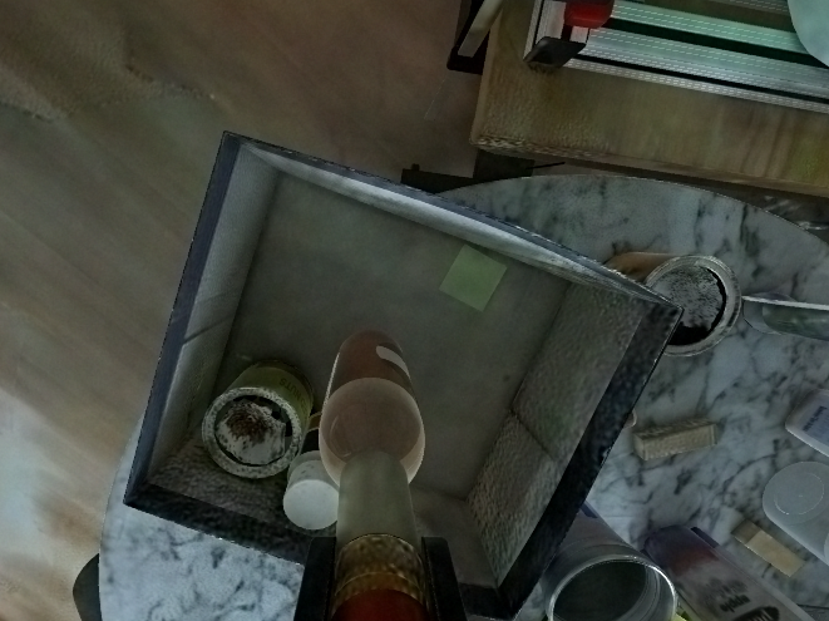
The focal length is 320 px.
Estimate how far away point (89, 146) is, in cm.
98.9
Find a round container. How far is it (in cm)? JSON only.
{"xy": [623, 595], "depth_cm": 27.0}
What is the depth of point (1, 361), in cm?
110.5
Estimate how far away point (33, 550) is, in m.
1.236
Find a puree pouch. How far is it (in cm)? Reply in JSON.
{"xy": [699, 570], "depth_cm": 32.7}
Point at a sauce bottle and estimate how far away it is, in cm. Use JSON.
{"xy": [374, 409], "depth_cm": 13.0}
